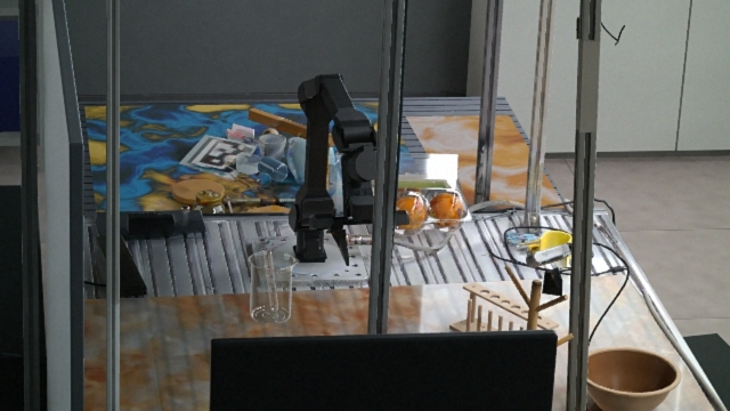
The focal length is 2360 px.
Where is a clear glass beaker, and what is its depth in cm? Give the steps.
Pixel: (264, 287)
Edge pixels: (273, 250), (273, 323)
Size in pixels = 323 - 250 = 73 px
True size ≈ 14.8 cm
Distance = focal length × true size / size in pixels = 2360 × 14.8 / 73 = 478.5 cm
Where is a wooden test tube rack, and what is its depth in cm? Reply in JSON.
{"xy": [475, 290], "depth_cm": 463.2}
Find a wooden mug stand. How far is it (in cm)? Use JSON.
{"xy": [534, 305], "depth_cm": 403.1}
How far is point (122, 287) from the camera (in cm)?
472.6
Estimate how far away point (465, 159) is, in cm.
576.4
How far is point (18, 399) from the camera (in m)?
4.630
